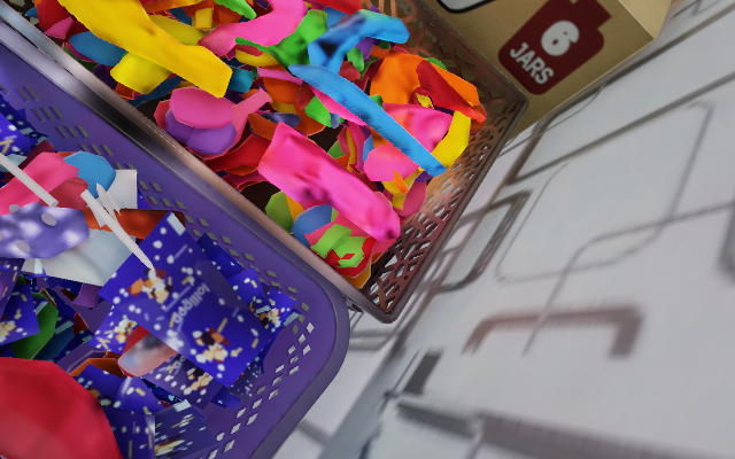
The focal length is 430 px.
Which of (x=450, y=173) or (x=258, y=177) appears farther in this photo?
(x=450, y=173)

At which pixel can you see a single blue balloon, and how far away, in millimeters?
(346, 91), 244 millimeters

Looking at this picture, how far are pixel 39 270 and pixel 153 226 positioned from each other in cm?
4.3

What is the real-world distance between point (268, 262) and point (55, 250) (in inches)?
3.41

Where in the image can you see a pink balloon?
(293, 168)

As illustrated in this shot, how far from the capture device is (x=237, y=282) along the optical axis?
18.0 cm

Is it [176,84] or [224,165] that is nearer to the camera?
[224,165]

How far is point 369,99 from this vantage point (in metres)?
0.249

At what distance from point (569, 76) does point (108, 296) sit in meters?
0.292

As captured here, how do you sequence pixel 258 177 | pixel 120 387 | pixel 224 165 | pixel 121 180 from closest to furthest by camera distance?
1. pixel 120 387
2. pixel 121 180
3. pixel 224 165
4. pixel 258 177

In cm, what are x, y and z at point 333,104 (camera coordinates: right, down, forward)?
(-2.0, -7.3, 24.8)

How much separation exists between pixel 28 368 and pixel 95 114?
111 mm

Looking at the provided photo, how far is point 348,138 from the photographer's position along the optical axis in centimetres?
27.3

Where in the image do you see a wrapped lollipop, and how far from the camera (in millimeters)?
[198,304], 160 millimeters

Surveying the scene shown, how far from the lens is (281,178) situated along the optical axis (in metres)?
0.216

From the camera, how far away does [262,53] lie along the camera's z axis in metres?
0.247

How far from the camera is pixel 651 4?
247 millimetres

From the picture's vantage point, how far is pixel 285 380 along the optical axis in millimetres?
209

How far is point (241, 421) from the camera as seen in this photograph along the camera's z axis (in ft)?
0.665

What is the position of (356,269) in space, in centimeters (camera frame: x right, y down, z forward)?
(-0.6, 2.2, 23.5)
